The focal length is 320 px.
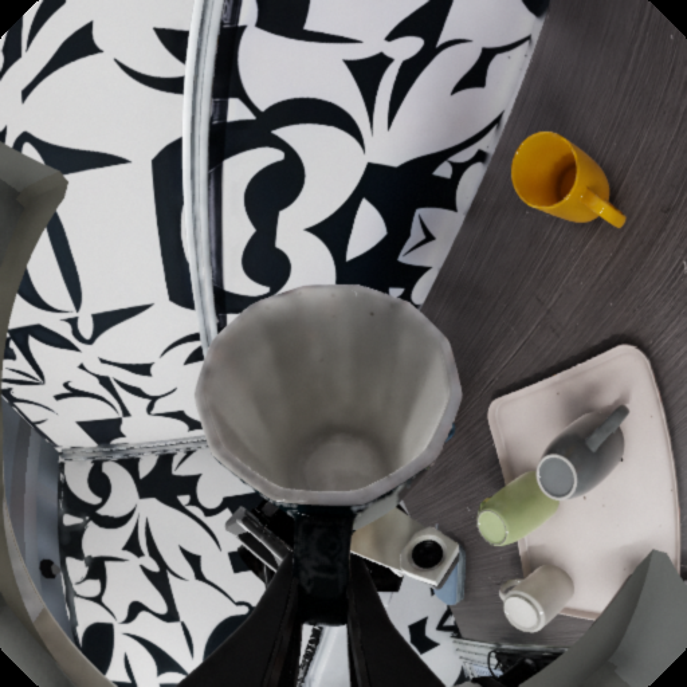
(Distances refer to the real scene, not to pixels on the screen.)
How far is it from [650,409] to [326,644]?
1.376 ft

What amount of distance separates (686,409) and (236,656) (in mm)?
393

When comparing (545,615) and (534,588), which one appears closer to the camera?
(545,615)

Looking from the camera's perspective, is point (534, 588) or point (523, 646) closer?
point (534, 588)

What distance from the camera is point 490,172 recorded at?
0.393m

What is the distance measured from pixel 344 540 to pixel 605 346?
36.3cm

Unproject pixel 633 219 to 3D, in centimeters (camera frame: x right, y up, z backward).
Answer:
(30.7, 13.1, -21.5)

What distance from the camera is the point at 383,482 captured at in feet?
0.239

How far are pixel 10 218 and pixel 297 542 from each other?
0.296 feet

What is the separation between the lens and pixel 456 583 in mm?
501

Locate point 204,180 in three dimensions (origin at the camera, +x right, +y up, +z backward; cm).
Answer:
(-15.8, 18.6, -30.4)

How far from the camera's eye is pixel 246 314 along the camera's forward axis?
11.3 cm

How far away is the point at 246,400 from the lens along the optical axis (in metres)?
0.128

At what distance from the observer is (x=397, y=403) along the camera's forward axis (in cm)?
15.1

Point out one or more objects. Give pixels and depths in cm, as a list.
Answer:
- light green mug (509,505): 31.9 cm
- grey mug (562,470): 23.8 cm
- dark green mug (326,446): 18.9 cm
- yellow mug (577,180): 19.8 cm
- white mug (530,597): 27.4 cm

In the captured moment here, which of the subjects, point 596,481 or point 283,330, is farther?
point 596,481

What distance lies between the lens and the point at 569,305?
317 millimetres

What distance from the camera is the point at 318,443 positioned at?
190 millimetres
